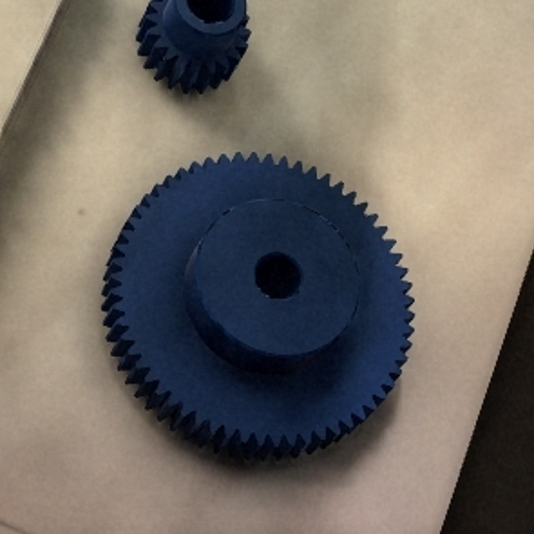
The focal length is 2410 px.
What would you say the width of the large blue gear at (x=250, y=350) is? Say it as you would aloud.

sixty-two millimetres

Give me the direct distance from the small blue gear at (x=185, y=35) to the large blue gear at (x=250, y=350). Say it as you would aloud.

sixty-nine millimetres

